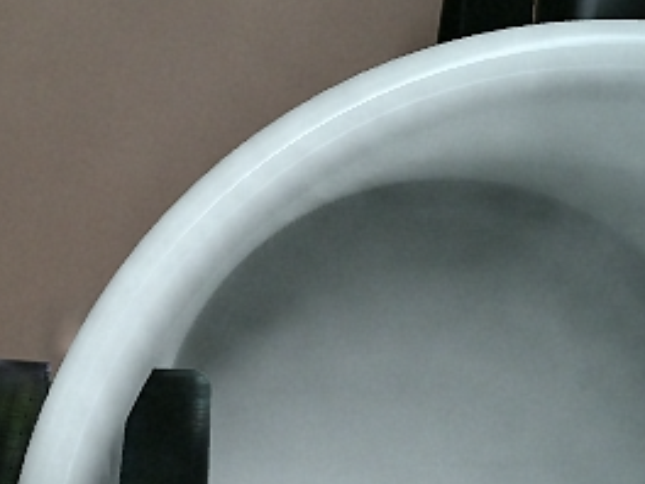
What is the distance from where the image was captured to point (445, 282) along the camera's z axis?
184 millimetres

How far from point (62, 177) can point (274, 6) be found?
0.044 meters

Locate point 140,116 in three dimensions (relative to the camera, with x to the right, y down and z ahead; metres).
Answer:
(-0.030, -0.020, 0.203)

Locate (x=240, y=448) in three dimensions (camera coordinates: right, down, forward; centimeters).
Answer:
(-1.2, 3.0, 18.1)

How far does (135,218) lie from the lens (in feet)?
0.664

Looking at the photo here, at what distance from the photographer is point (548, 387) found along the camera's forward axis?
18.4 cm

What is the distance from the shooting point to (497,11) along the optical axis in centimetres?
16.7

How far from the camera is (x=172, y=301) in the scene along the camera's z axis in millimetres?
99

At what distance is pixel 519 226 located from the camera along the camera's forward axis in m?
0.184

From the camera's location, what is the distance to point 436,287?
0.183 meters

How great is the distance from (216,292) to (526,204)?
0.152 feet

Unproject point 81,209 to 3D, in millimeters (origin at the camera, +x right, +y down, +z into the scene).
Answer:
(-39, -5, 202)

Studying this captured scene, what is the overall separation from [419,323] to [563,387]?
2.3 cm

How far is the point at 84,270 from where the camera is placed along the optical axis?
202mm

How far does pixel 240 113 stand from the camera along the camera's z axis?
0.204 meters
